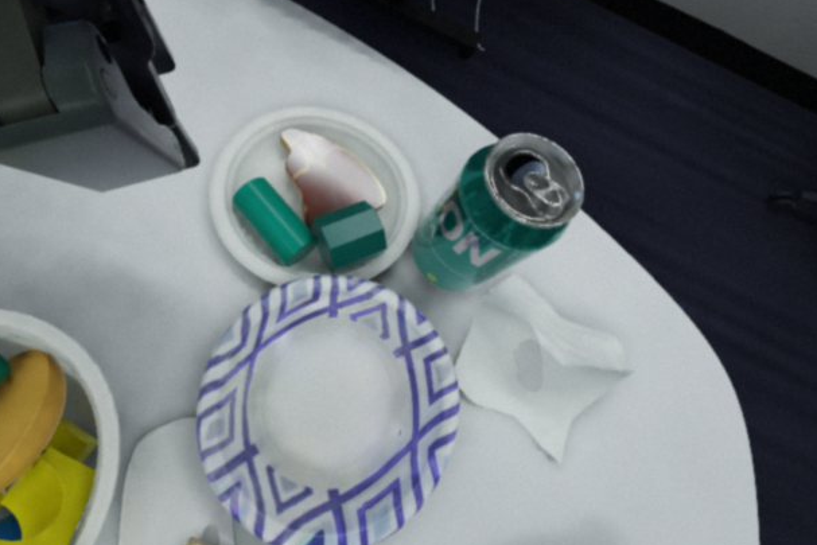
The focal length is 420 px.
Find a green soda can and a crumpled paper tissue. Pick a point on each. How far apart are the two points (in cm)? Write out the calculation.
Green soda can: pixel (470, 226), depth ≈ 22.3 cm
Crumpled paper tissue: pixel (524, 316), depth ≈ 28.2 cm
Gap across the image ≈ 7.9 cm
Depth gap = 28.2 − 22.3 = 5.9 cm
Distance = √(gap across the image² + depth gap²) = √(7.9² + 5.9²) = 9.9 cm
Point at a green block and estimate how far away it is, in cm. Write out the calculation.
Position in the image: (360, 232)
Edges: (339, 210), (360, 263)
Size in the image = √((360 − 339)² + (263 − 210)²) = 57 px
Real size ≈ 3.9 cm
Depth = focal length × real size ÷ size in the image = 420 × 3.9 ÷ 57 = 28.7 cm
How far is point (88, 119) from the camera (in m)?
0.08
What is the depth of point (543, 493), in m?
0.28
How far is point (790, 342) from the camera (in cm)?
124.6
